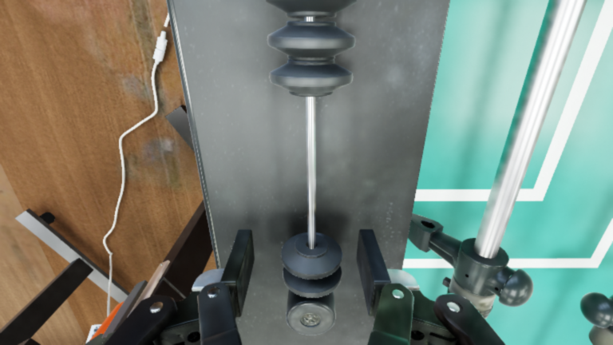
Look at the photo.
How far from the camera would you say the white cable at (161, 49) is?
About 89.7 cm
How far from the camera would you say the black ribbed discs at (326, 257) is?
About 14.1 cm
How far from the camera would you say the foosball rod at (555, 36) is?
About 15.2 cm
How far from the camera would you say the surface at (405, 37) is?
About 12.2 cm
